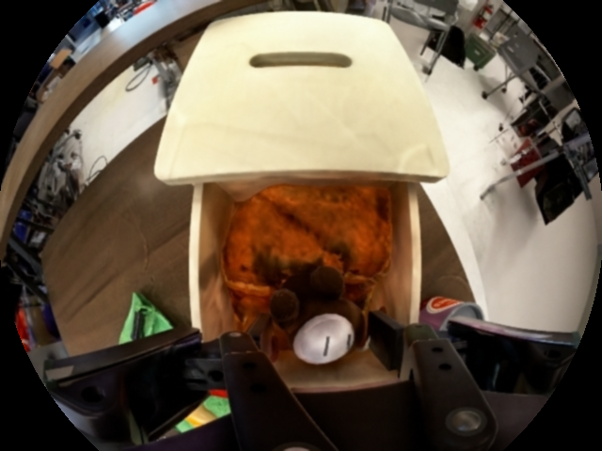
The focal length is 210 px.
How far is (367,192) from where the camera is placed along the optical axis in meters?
0.112

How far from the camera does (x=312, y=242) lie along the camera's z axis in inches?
4.26

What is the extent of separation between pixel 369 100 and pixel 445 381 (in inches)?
4.41

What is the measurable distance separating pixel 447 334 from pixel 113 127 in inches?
74.59

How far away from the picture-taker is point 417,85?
0.297 ft

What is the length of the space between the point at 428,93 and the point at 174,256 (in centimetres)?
165.0

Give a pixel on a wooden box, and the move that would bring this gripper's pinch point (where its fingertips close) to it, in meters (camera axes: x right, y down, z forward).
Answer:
(280, 117), offset (-0.020, -0.109, -0.026)

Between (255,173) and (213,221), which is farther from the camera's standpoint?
(213,221)

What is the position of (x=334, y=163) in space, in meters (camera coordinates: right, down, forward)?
(0.014, -0.025, 0.082)

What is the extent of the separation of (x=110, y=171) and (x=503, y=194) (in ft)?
6.171

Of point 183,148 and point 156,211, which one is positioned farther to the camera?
point 156,211

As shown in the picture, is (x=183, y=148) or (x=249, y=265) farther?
(x=249, y=265)

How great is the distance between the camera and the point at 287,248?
0.107 m

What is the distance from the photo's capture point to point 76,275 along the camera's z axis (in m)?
0.176

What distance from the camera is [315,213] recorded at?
0.108m

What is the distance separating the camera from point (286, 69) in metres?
0.090

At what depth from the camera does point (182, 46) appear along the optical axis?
0.766 metres

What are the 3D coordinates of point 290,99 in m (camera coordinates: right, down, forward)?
(-0.005, -0.060, 0.087)

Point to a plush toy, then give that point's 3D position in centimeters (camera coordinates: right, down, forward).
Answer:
(298, 310), at (-0.1, 4.3, 9.9)
